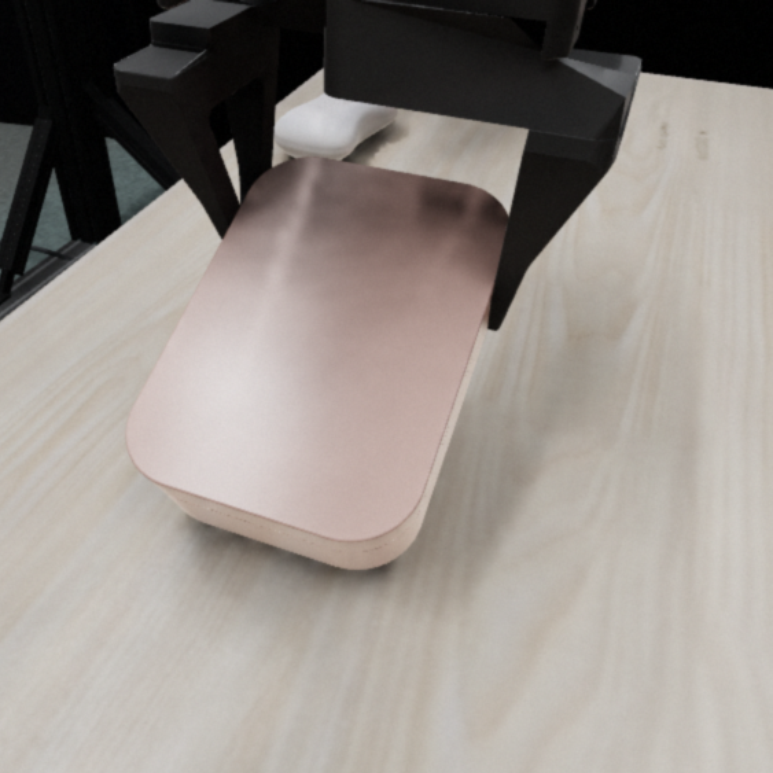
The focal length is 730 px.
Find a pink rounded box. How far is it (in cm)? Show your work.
Location: (352, 309)
Endpoints: (188, 303), (465, 396)
Apparent size = √((465 - 188)² + (396 - 303)²) = 292 px
Physical size ≈ 8.8 cm
Distance from the camera = focal length · physical size / apparent size = 730 · 8.8 / 292 = 22.0 cm
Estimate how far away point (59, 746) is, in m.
0.185
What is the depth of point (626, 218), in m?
0.401
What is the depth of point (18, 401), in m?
0.281
